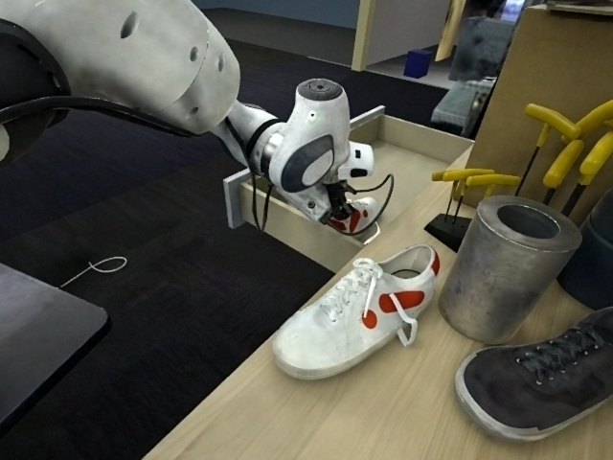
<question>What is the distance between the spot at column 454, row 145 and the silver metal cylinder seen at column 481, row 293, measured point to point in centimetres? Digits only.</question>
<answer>87.4</answer>
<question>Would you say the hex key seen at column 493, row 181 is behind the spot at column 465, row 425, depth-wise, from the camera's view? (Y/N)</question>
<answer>Y.</answer>
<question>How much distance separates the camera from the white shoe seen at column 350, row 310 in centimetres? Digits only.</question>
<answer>38.3</answer>
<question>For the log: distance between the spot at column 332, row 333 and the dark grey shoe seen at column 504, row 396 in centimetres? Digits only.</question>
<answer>17.5</answer>
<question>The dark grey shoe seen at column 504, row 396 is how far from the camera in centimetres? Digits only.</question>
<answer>32.6</answer>
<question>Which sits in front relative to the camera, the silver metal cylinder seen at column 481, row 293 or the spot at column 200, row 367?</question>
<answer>silver metal cylinder seen at column 481, row 293</answer>
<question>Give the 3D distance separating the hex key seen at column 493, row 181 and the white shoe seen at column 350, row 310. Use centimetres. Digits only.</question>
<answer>30.3</answer>
